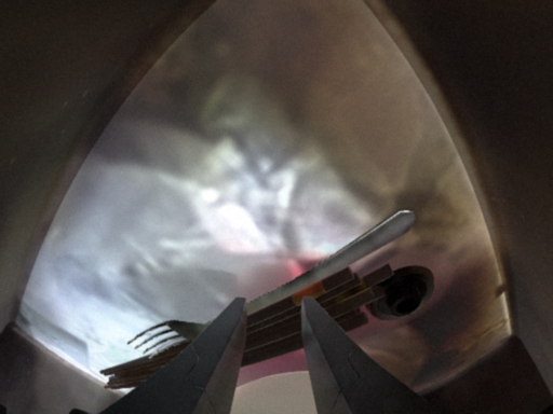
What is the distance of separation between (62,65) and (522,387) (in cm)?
36.5

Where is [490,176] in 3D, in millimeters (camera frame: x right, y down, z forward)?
(90, -13, 94)

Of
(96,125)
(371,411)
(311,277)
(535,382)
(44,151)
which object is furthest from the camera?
(535,382)

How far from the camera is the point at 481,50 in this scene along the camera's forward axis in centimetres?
4.9

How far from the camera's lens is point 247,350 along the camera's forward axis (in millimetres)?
146

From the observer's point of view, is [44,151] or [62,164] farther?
[62,164]

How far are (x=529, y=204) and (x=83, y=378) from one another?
35.8cm

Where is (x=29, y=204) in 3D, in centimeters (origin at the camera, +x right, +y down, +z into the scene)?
(-10.0, -0.1, 8.3)

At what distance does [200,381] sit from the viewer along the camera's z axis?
0.188 feet

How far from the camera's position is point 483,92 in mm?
62

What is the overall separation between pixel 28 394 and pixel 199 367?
256mm

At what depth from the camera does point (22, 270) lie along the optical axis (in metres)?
0.124

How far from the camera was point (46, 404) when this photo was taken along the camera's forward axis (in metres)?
0.150

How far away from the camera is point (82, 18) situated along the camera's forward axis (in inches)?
1.47

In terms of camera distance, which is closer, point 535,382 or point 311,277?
point 311,277

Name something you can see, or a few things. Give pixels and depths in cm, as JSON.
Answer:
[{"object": "silver fork", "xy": [304, 280], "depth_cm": 12.1}]

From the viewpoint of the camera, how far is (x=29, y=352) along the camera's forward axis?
0.554 feet

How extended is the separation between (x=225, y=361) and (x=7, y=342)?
26.5 centimetres
